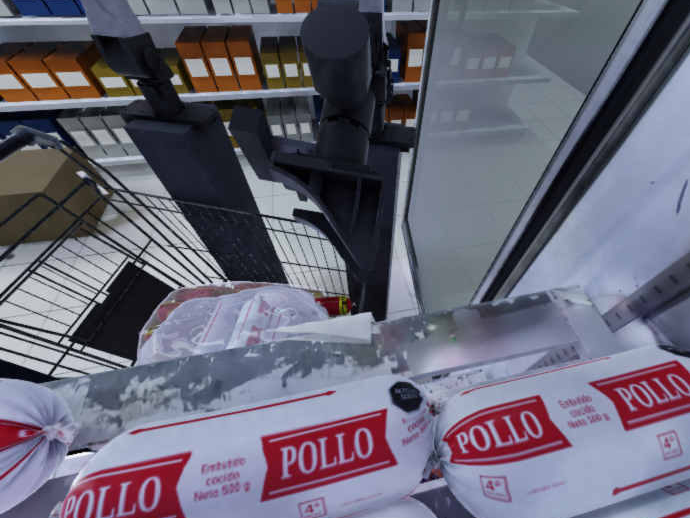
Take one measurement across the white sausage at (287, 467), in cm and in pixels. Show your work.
True span ~ 17.2 cm
Endpoints: (49, 516), (433, 438)
Span in pixels = sqrt((433 - 49)**2 + (516 - 438)**2) = 392 px
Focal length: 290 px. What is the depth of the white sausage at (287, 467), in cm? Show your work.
Distance from the camera = focal length * true span / span in pixels = 290 * 17.2 / 392 = 12.7 cm
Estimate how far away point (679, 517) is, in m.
0.135
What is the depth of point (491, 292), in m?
0.474
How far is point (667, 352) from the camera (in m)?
0.177
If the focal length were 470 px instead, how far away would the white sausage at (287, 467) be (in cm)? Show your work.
Distance from the camera = focal length * true span / span in pixels = 470 * 17.2 / 392 = 20.6 cm
